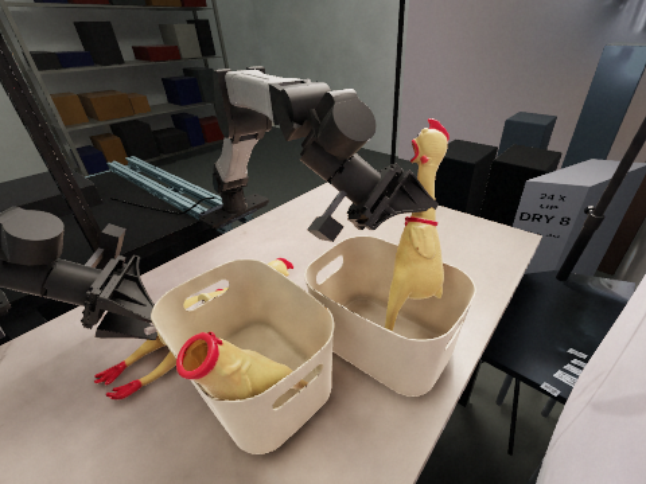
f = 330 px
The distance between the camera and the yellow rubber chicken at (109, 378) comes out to 55.9 cm.
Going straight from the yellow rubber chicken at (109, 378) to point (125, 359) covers 3.3 cm.
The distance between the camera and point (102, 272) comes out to 51.5 cm.
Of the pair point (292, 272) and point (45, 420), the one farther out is point (292, 272).
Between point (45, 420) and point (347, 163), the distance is 57.3 cm.
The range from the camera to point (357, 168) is 44.6 cm.
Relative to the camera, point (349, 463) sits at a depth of 42.7 cm.
